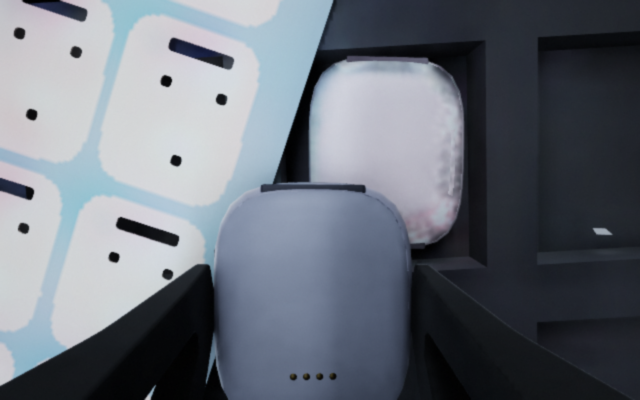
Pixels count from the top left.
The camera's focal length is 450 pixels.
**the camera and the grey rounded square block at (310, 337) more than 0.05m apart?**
Yep

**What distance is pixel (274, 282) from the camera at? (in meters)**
0.094m or so.

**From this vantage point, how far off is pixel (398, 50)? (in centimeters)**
I'd estimate 12.4cm.

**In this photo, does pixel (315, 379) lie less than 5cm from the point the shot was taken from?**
Nope

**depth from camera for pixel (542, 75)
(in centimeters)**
13.5cm, roughly.

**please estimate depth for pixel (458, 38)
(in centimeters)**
It's about 11.9cm away.

